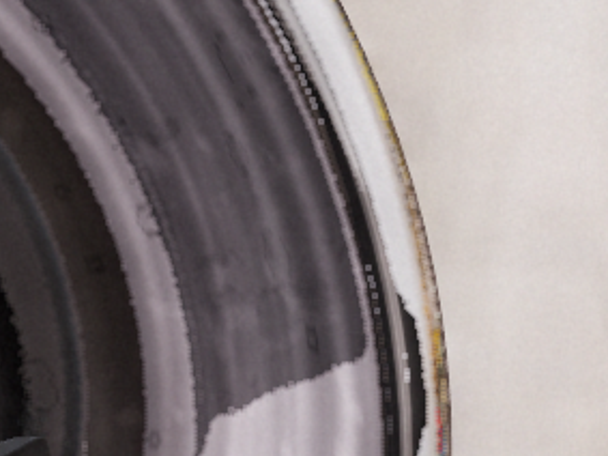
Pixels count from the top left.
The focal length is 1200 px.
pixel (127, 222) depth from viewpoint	17.2 centimeters
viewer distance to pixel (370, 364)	13.2 centimeters
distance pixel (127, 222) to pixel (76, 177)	1.0 centimeters
